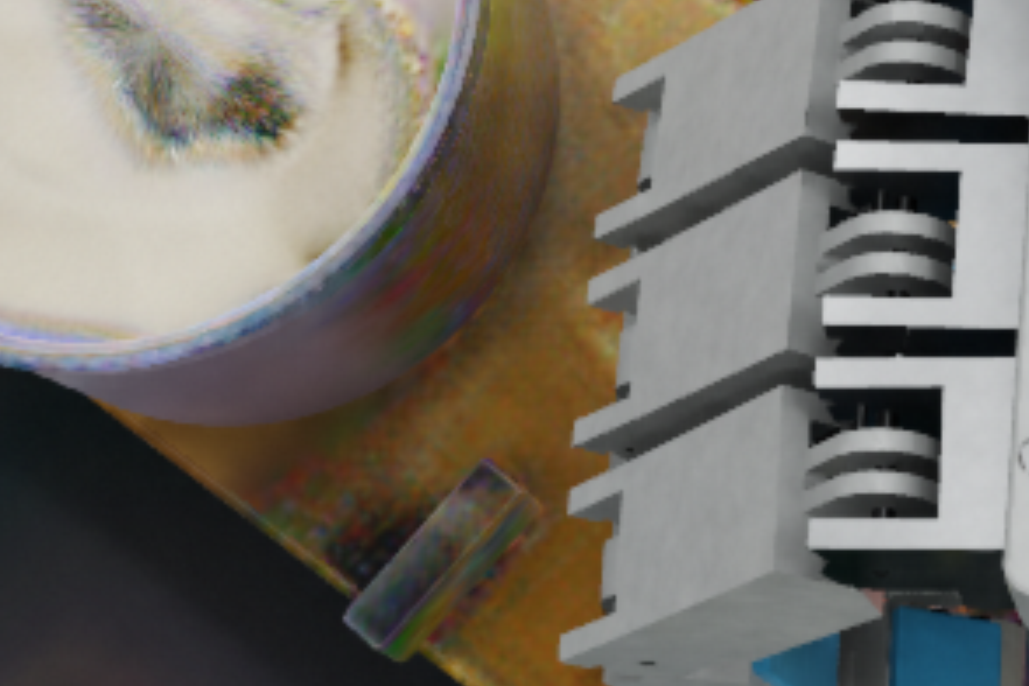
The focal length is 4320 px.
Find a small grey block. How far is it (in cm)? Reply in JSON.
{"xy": [435, 558], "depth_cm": 75.5}
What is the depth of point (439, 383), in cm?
78.4
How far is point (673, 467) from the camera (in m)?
0.608
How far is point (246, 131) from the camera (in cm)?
73.3
